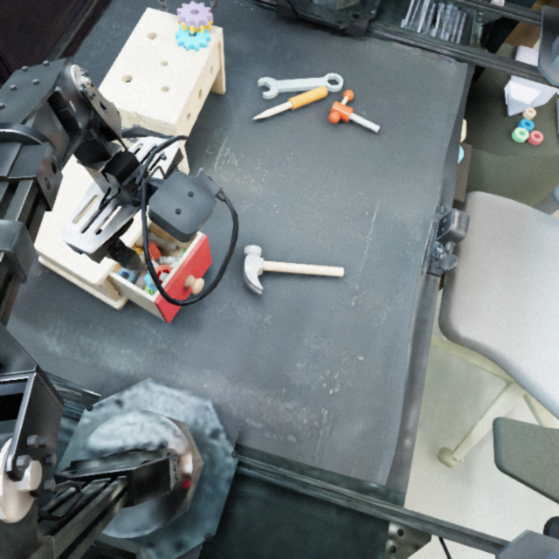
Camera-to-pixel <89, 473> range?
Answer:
36.1 centimeters
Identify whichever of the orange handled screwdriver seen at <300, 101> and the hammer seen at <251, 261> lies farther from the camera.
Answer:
The orange handled screwdriver
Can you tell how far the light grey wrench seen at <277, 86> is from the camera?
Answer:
80.7 centimeters
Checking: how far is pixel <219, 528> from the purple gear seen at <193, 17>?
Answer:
71.7 centimeters
